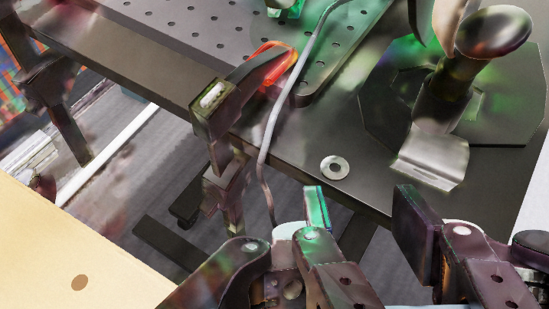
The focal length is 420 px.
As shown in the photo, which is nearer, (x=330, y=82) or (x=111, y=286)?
(x=111, y=286)

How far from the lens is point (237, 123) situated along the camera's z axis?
30.9cm

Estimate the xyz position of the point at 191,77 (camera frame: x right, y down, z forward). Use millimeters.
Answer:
(-66, -61, 336)

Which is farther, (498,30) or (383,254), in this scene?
(383,254)

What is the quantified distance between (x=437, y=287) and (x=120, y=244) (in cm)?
113.7

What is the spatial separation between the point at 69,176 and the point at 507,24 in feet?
4.264

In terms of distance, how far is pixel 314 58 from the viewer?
1.073ft

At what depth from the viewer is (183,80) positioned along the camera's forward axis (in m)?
0.334

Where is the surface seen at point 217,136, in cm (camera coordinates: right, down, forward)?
(-3.7, -1.2, 27.0)

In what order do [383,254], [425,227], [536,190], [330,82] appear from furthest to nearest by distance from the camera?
[536,190]
[383,254]
[330,82]
[425,227]

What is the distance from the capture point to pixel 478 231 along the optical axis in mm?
125

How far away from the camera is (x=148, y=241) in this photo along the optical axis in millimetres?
1059

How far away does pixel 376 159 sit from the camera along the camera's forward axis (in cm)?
29.1

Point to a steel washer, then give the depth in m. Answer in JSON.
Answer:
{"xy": [324, 167], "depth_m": 0.283}

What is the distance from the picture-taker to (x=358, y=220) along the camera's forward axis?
3.567 ft

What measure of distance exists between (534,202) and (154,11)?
1250mm

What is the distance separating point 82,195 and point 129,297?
1134mm

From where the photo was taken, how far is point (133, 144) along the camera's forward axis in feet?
4.425
